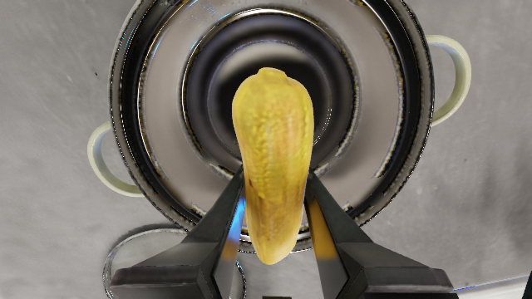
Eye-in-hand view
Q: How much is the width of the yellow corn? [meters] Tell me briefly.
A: roughly 0.03 m
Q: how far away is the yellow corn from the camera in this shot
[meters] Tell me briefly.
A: About 0.10 m.
